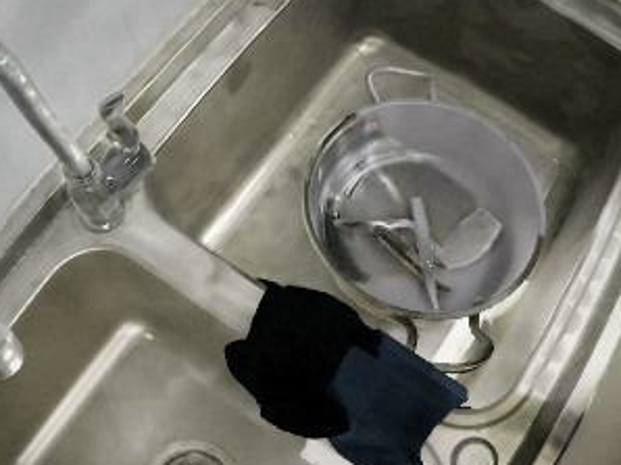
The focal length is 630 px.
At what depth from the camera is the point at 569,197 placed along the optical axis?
0.75 m

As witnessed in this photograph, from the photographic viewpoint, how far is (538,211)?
0.66 m

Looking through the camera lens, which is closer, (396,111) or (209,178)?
(209,178)

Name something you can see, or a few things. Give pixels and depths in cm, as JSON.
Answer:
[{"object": "metal utensil", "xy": [478, 236], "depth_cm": 73.3}, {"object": "black cloth", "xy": [288, 324], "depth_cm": 47.7}, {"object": "steel pot", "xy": [359, 186], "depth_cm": 77.3}, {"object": "dark blue cloth", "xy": [413, 405], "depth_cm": 45.3}]

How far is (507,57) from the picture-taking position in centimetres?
75.3

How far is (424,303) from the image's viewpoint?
2.317ft

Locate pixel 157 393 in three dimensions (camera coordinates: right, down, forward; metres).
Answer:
(-0.163, 0.172, 0.644)

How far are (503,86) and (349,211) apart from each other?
0.894 ft

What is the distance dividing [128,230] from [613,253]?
439 millimetres

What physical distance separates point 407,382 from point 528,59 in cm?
47.0

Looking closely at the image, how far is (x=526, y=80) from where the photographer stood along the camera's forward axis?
762 mm

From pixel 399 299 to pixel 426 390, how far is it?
254 mm

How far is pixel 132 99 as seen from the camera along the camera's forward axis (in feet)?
1.89

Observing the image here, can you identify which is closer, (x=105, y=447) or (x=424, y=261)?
(x=105, y=447)

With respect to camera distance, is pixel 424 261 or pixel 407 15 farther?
pixel 407 15

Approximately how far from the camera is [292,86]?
0.75 m

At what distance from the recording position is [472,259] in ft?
2.37

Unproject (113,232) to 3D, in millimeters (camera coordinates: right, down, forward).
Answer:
(-172, -2, 533)
